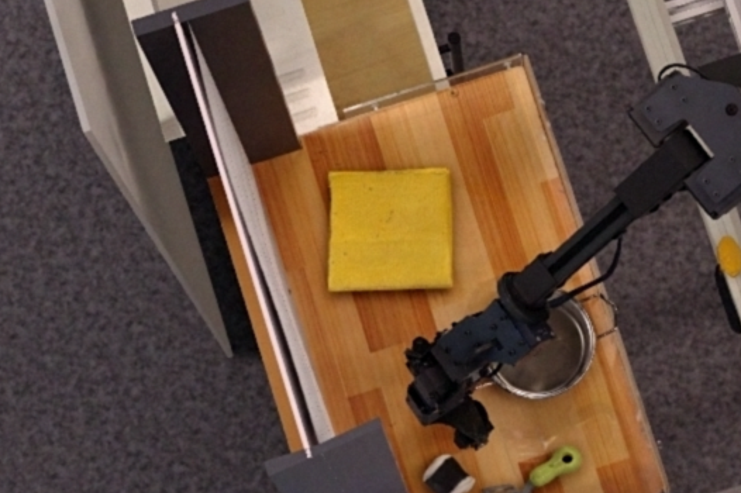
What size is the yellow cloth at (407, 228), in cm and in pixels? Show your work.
Real size ≈ 10.4 cm
Edges: (329, 230), (452, 228)
Size in pixels = √((452 − 329)² + (230 − 228)²) = 123 px
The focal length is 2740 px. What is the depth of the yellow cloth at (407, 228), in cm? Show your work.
Depth = focal length × real size ÷ size in pixels = 2740 × 10.4 ÷ 123 = 231.7 cm
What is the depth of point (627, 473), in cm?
229.2
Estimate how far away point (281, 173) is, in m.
2.354
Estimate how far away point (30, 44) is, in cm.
301.6
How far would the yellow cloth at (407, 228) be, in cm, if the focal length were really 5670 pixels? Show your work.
Depth = focal length × real size ÷ size in pixels = 5670 × 10.4 ÷ 123 = 479.4 cm
